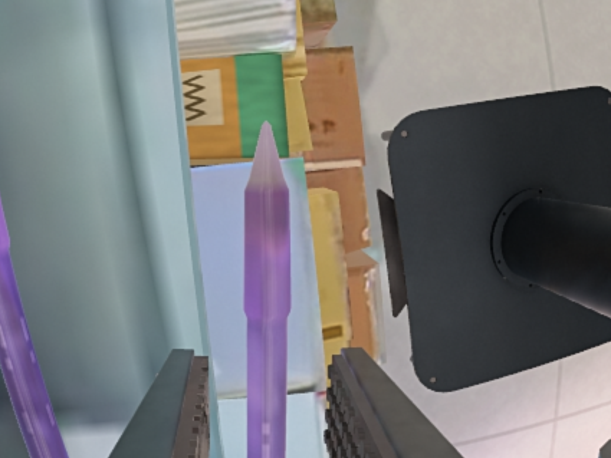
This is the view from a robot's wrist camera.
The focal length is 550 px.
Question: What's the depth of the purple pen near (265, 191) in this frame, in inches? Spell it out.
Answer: Five inches.

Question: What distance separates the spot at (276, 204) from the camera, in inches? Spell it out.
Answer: Five inches.

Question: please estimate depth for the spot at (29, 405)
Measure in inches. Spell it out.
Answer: Five inches.

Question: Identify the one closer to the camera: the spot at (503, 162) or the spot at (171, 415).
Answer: The spot at (171, 415).

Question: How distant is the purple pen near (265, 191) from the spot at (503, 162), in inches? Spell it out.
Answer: Thirty-six inches.

